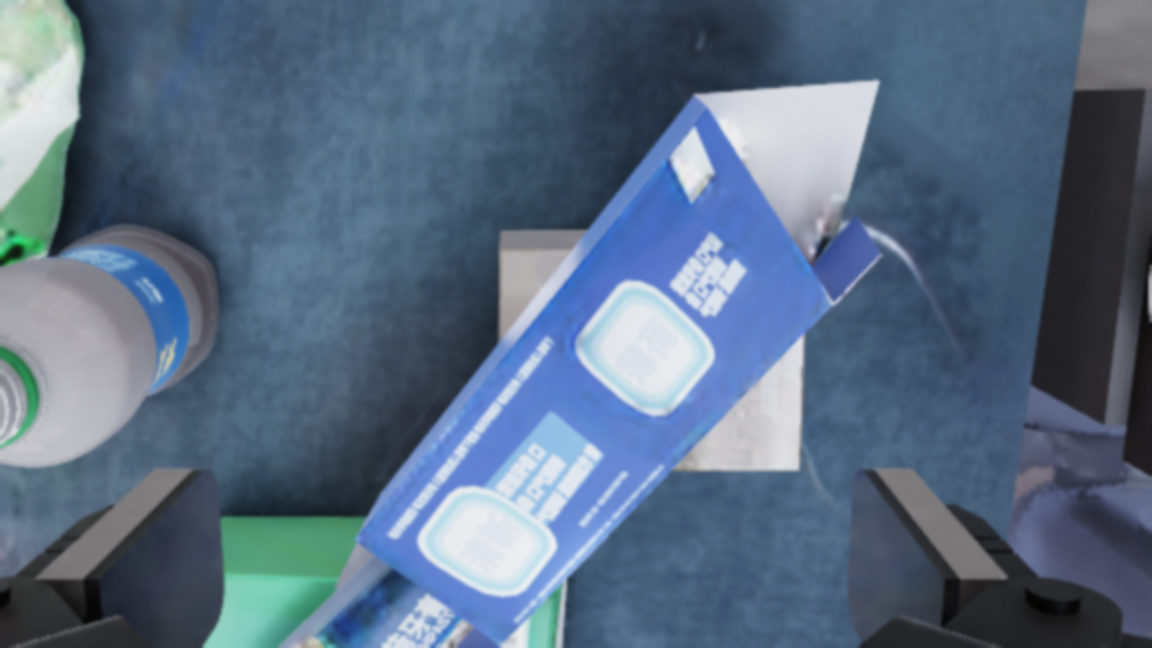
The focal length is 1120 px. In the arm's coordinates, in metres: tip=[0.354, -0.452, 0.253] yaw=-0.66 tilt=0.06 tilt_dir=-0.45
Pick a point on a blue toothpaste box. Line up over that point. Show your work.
Blue toothpaste box: pixel (584, 443)
Spot straight below the gripper: (523, 276)
Error right in the picture ≈ 0.019 m
Error up in the picture ≈ -0.047 m
Picture right, in the arm's axes = (cos(yaw), sin(yaw)) = (cos(-0.66), sin(-0.66)) = (0.790, -0.613)
Picture up, in the arm's axes = (-sin(yaw), cos(yaw)) = (0.613, 0.790)
Move = error right × picture right + error up × picture up = 0.019 × (0.790, -0.613) + (-0.047) × (0.613, 0.790) = (-0.014, -0.049) m
Goal = tip + move = (0.354, -0.452) + (-0.014, -0.049) = (0.340, -0.501) m
Length of the move = √((-0.014)² + (-0.049)²) = 0.051 m
Already lined up (within 0.02 m)? 0.051 ≥ 0.02, so no
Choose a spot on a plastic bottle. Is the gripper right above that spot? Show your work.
Plastic bottle: pixel (112, 299)
Spot straight below the gripper: (523, 276)
Error right in the picture ≈ -0.123 m
Error up in the picture ≈ 0.000 m
Picture right, in the arm's axes = (cos(yaw), sin(yaw)) = (cos(-0.66), sin(-0.66)) = (0.790, -0.613)
Picture up, in the arm's axes = (-sin(yaw), cos(yaw)) = (0.613, 0.790)
Move = error right × picture right + error up × picture up = -0.123 × (0.790, -0.613) + 0.000 × (0.613, 0.790) = (-0.097, 0.075) m
Goal = tip + move = (0.354, -0.452) + (-0.097, 0.075) = (0.257, -0.377) m
Length of the move = √((-0.097)² + 0.075²) = 0.123 m
Lined up (within 0.02 m)? 0.123 ≥ 0.02, so no
